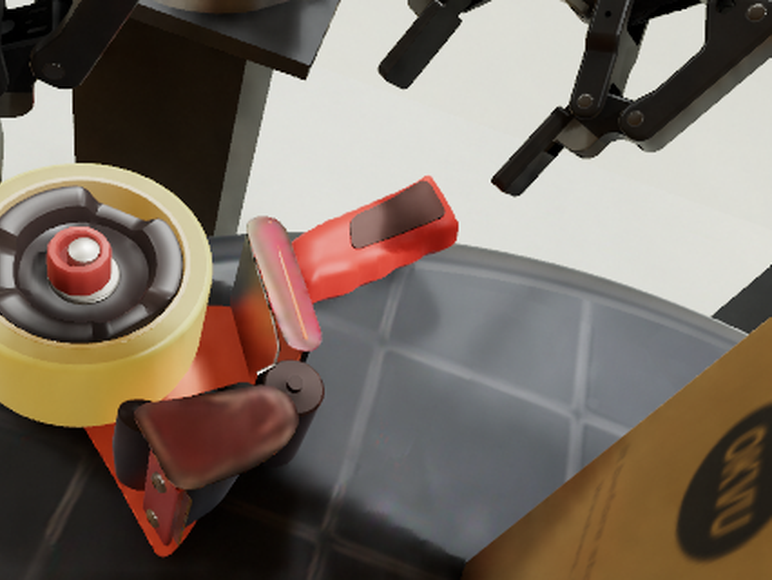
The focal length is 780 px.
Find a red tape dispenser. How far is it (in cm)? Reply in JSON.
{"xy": [245, 390], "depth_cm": 27.6}
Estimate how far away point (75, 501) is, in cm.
30.5
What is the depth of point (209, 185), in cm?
64.4
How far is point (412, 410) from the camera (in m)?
0.361
